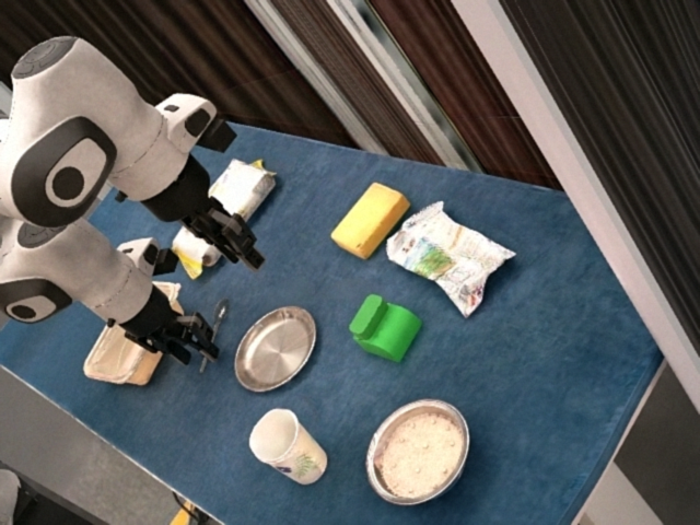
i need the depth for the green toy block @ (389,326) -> 1.33 m
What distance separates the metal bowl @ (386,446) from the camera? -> 1.22 m
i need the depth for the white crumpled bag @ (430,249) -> 1.38 m
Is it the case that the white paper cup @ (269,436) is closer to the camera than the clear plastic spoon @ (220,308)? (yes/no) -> Yes
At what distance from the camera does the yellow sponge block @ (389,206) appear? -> 1.47 m
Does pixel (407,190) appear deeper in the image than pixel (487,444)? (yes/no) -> Yes
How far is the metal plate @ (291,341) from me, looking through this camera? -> 1.46 m
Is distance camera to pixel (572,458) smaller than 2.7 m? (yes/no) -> Yes
